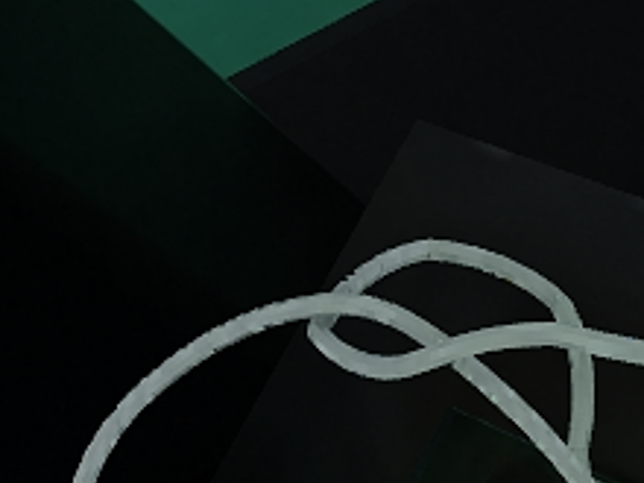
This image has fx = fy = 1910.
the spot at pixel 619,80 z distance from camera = 103 centimeters.
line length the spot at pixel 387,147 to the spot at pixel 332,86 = 6 centimeters.
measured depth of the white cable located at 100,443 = 38 centimeters.
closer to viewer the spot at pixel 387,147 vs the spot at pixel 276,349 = The spot at pixel 276,349.
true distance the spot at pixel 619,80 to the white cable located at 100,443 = 69 centimeters.
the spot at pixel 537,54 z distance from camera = 106 centimeters.
